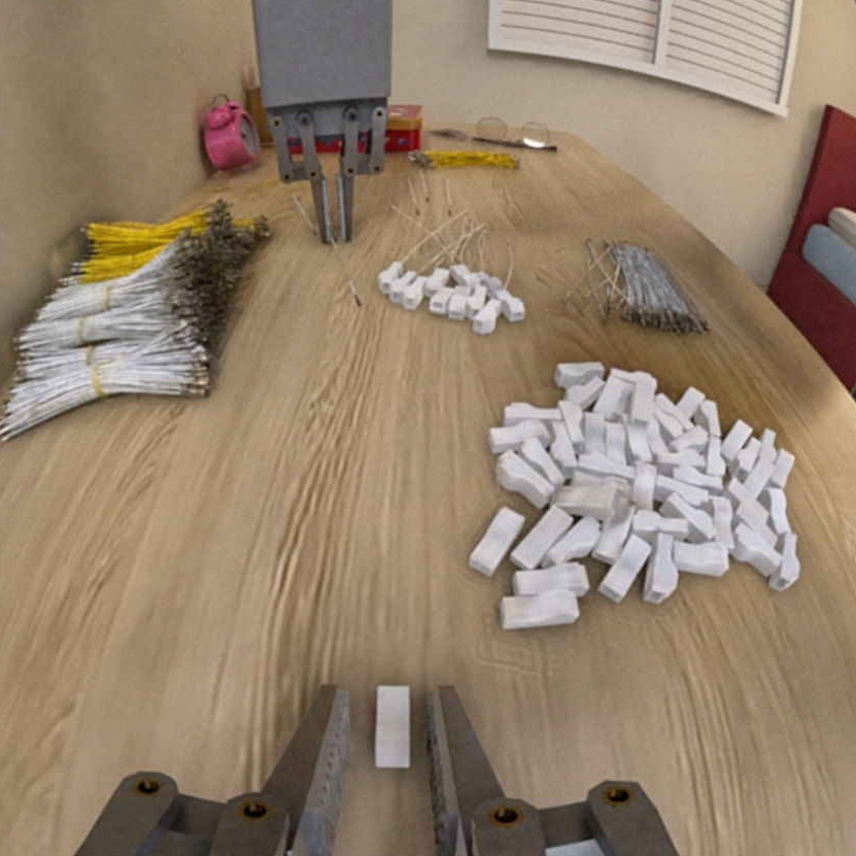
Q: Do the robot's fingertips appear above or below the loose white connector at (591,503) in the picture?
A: The robot's fingertips appear below the loose white connector at (591,503) in the picture.
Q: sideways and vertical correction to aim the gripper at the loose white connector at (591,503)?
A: Roughly 7.8 centimetres to the right and 5.8 centimetres up.
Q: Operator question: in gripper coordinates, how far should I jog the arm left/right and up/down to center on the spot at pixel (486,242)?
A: To line the gripper up with the spot at pixel (486,242) in its own frame, it should move 7.7 centimetres to the right and 25.3 centimetres up.
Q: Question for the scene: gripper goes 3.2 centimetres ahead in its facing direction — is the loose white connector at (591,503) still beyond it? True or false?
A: True
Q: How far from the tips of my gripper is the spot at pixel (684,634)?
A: Distance is 11.5 centimetres.
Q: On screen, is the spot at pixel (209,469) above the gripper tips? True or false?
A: True.
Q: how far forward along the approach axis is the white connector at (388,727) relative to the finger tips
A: 0.7 centimetres.
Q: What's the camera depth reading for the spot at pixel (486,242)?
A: The camera is 38.1 centimetres from the spot at pixel (486,242).
